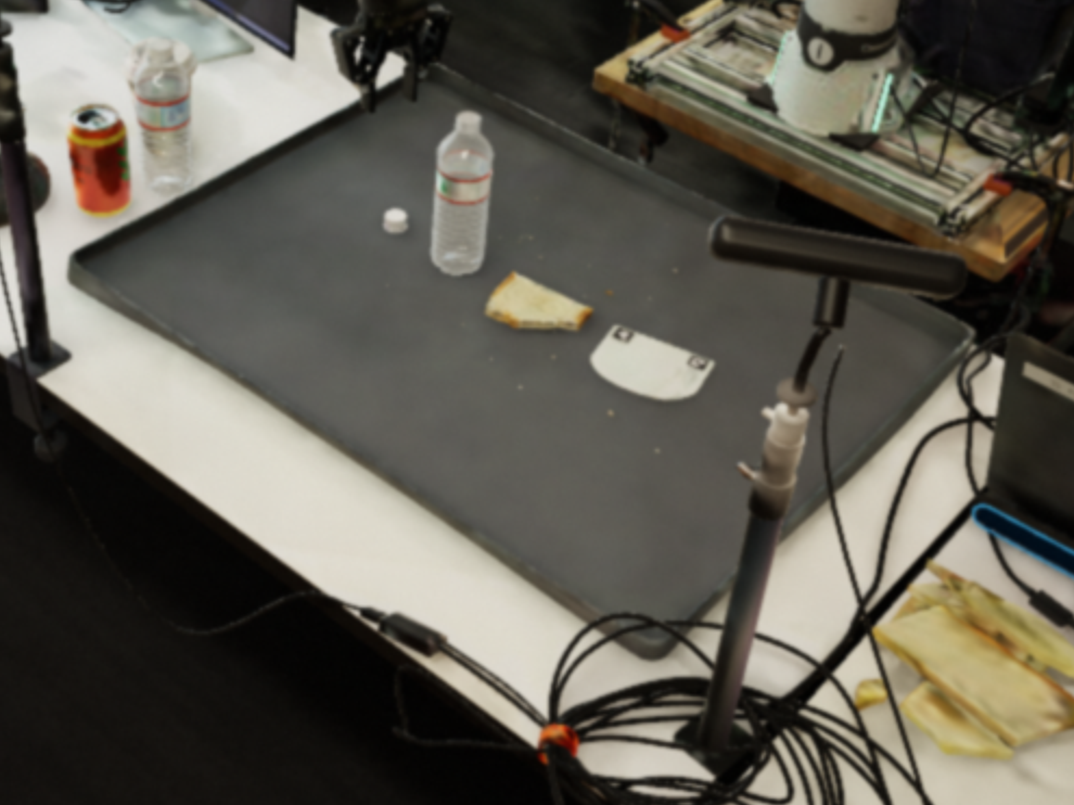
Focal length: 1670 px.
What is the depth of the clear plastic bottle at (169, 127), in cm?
195.4
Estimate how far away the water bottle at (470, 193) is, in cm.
185.9
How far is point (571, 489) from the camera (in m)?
1.628
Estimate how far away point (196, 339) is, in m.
1.774
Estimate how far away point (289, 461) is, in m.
1.644
